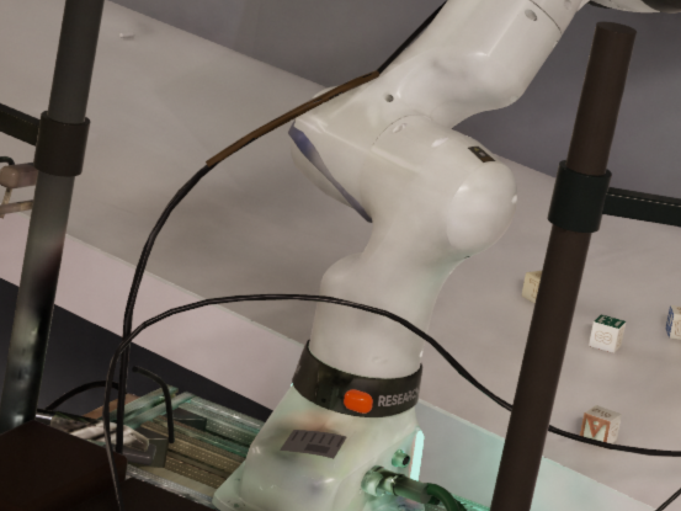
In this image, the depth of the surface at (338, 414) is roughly 2.79 metres.
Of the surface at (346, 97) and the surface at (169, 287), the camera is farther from the surface at (169, 287).
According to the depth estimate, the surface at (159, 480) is 2.83 metres from the camera.
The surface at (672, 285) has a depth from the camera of 3.47 metres.
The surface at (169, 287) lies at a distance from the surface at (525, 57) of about 0.63 metres.
